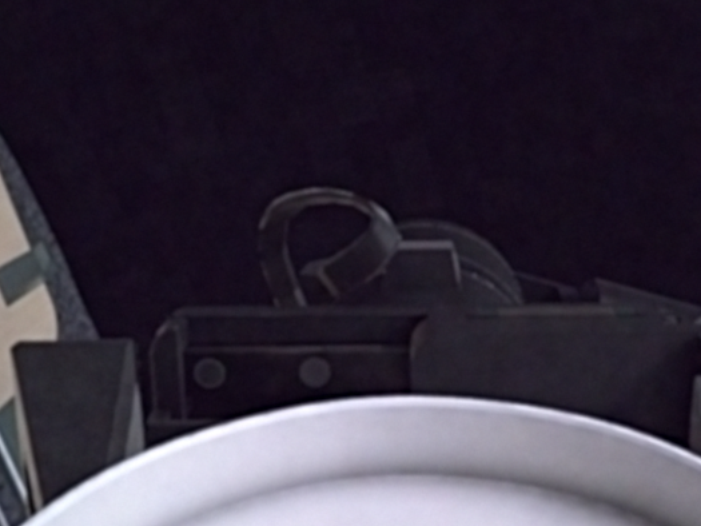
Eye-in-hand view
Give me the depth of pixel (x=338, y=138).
approximately 180.0 centimetres

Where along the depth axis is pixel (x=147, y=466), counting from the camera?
approximately 9.3 centimetres

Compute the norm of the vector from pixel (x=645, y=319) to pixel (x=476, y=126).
approximately 152.9 centimetres

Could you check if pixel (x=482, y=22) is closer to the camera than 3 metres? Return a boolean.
true

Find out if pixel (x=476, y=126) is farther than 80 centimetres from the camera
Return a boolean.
true

